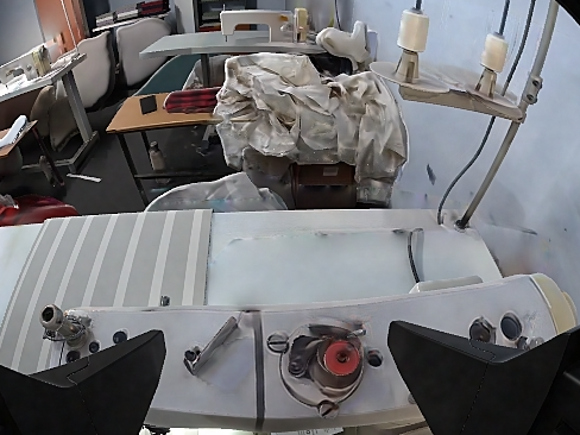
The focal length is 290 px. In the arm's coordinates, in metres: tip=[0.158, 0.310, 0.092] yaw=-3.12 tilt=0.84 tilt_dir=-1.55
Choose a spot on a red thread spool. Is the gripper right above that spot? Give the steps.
Red thread spool: at (342, 370)
Where the gripper would land: (272, 381)
Error right in the picture ≈ 0.038 m
Error up in the picture ≈ 0.000 m
Picture right, in the arm's axes = (cos(yaw), sin(yaw)) = (cos(-3.12), sin(-3.12)) = (-1.000, -0.022)
Picture up, in the arm's axes = (-sin(yaw), cos(yaw)) = (0.022, -1.000)
Move = error right · picture right + error up · picture up = 0.038 · (-1.000, -0.022) + 0.000 · (0.022, -1.000) = (-0.038, -0.001) m
Goal = tip + move = (0.158, 0.310) + (-0.038, -0.001) = (0.120, 0.309) m
Length of the move = √((-0.038)² + (-0.001)²) = 0.038 m
Lined up (within 0.02 m)? 0.038 ≥ 0.02, so no
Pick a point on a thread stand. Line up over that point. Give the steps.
Thread stand: at (485, 93)
Where the gripper would land: (272, 381)
Error right in the picture ≈ 0.310 m
Error up in the picture ≈ 0.285 m
Picture right, in the arm's axes = (cos(yaw), sin(yaw)) = (cos(-3.12), sin(-3.12)) = (-1.000, -0.022)
Picture up, in the arm's axes = (-sin(yaw), cos(yaw)) = (0.022, -1.000)
Move = error right · picture right + error up · picture up = 0.310 · (-1.000, -0.022) + 0.285 · (0.022, -1.000) = (-0.304, -0.292) m
Goal = tip + move = (0.158, 0.310) + (-0.304, -0.292) = (-0.146, 0.018) m
Length of the move = √((-0.304)² + (-0.292)²) = 0.422 m
Lined up before moving (within 0.02 m)? 0.422 ≥ 0.02, so no
